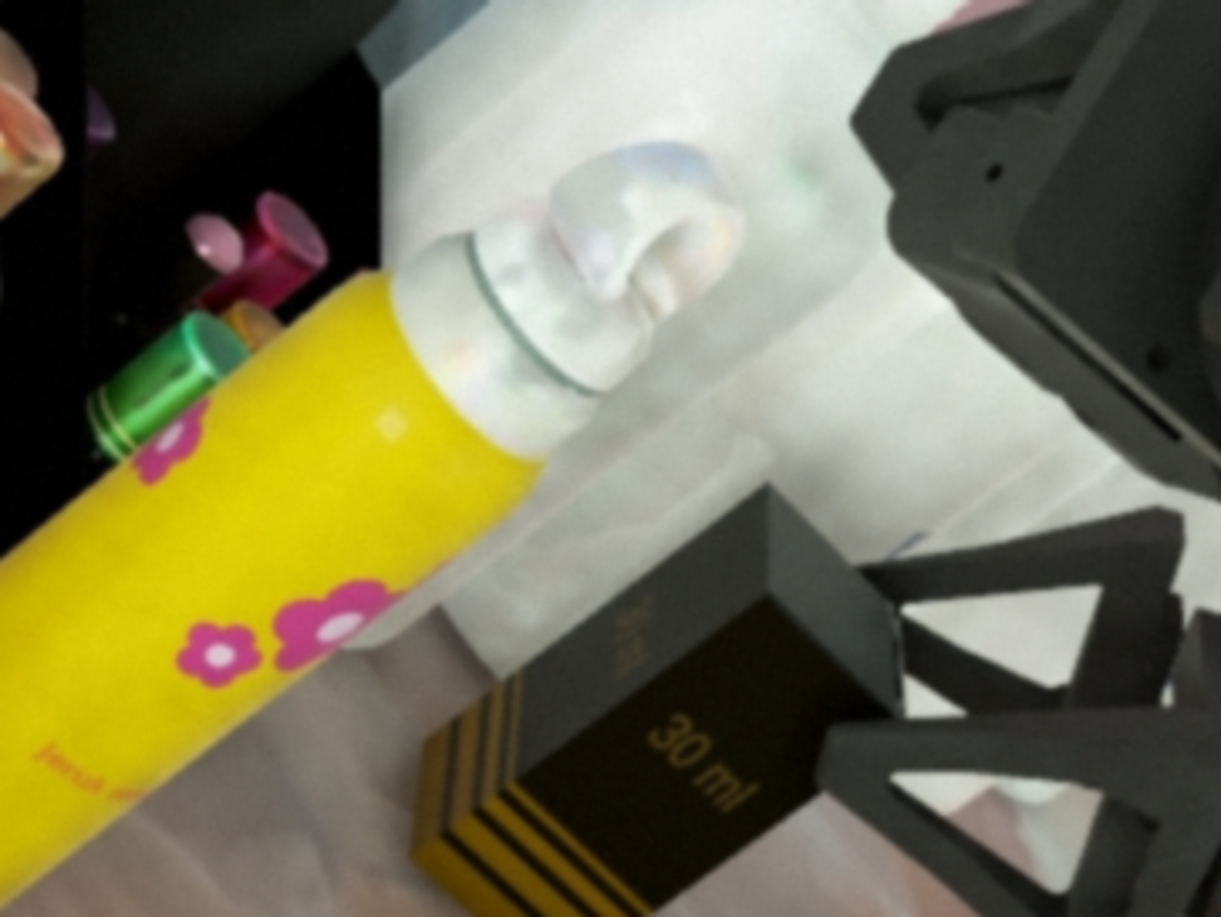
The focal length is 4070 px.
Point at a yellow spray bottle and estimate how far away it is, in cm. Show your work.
Pixel: (426, 456)
Edges: (88, 491), (259, 707)
Apparent span = sqrt((259 - 88)^2 + (707 - 491)^2) = 275 px
True span ≈ 4.6 cm
Distance from the camera = focal length * true span / apparent span = 4070 * 4.6 / 275 = 68.1 cm
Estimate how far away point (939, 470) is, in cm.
94.8
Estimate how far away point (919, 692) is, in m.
1.113
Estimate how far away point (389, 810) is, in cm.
89.0
